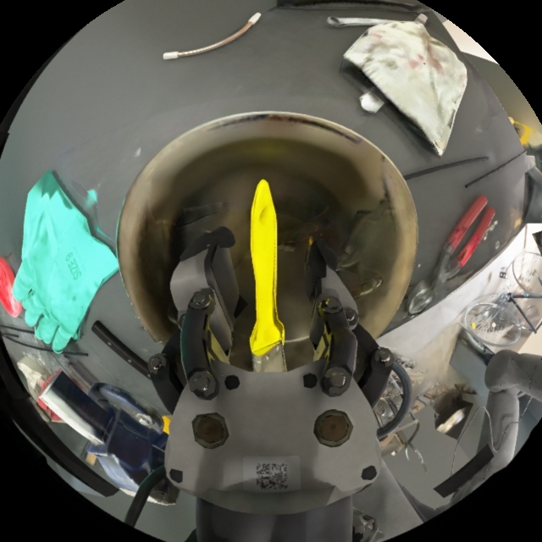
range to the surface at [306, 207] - 6.3 inches
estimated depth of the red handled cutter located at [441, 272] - 7.4 inches
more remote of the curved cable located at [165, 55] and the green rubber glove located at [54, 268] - the green rubber glove
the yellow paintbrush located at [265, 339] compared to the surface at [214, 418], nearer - the surface at [214, 418]
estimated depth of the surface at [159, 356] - 2.9 inches
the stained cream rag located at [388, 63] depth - 3.5 inches
